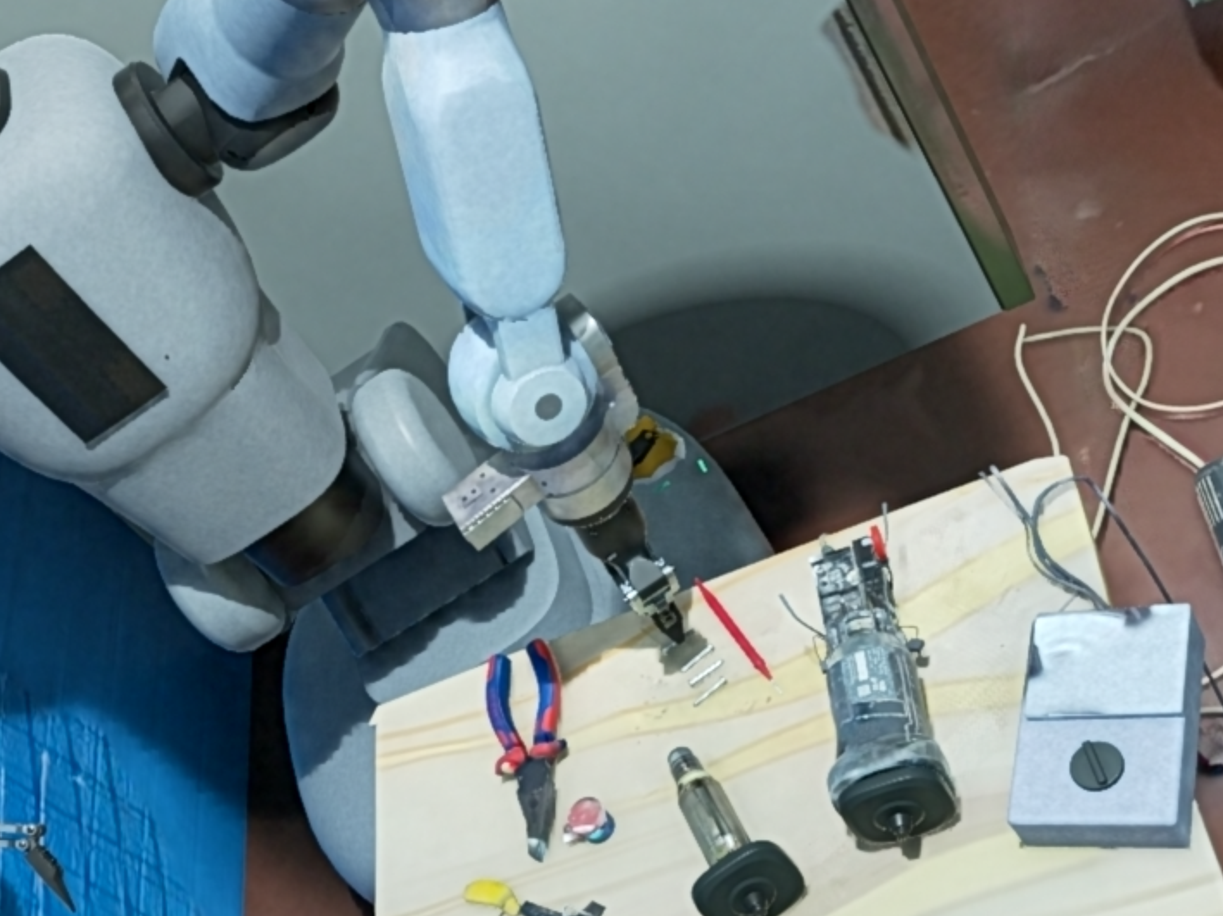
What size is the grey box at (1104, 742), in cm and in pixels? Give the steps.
True span ≈ 15.6 cm
Edges: (1097, 846), (1115, 609)
Apparent span = √((1115 − 1097)² + (846 − 609)²) = 238 px
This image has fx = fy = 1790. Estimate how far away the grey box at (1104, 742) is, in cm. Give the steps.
Distance = focal length × true span / apparent span = 1790 × 15.6 / 238 = 117.3 cm
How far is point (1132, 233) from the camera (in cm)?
204.4
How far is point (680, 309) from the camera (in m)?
2.045
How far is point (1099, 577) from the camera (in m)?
1.235
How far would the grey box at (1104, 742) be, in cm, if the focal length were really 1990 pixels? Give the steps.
Distance = focal length × true span / apparent span = 1990 × 15.6 / 238 = 130.4 cm
